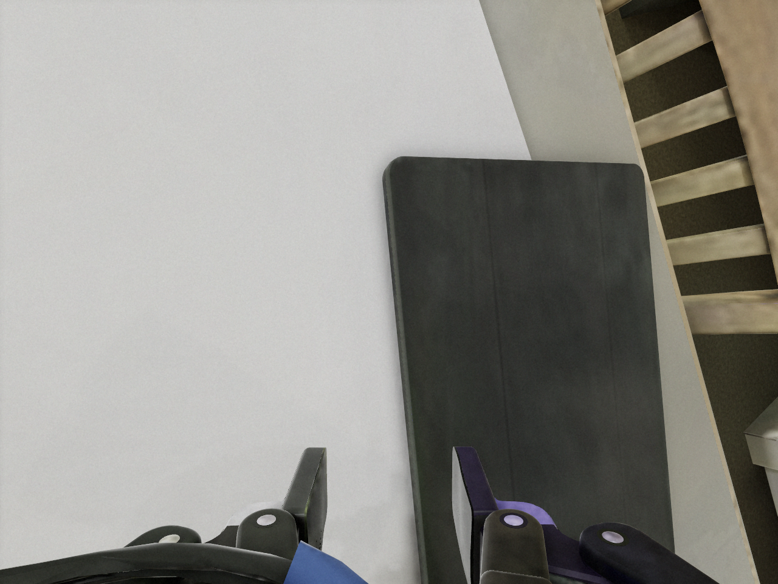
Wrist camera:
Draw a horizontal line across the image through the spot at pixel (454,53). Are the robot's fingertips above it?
No

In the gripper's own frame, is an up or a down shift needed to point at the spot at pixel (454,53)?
Up

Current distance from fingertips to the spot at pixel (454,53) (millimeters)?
262 millimeters

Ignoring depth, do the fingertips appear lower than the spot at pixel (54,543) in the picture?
No

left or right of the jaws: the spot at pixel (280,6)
Left

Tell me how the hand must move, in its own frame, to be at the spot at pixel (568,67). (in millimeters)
Right by 132 millimeters, up by 200 millimeters, forward by 231 millimeters

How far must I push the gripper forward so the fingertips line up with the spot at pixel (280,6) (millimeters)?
127 millimeters

